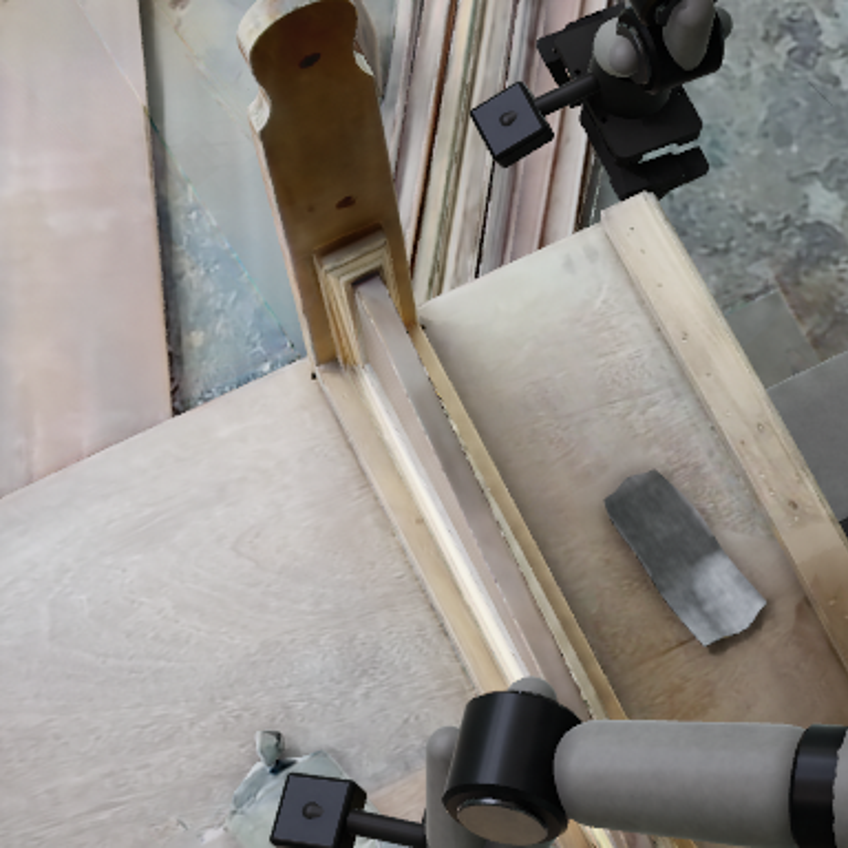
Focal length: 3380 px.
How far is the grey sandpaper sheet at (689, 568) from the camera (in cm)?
205.3
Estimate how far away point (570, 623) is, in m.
1.984
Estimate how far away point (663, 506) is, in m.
2.021
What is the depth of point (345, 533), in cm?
202.6
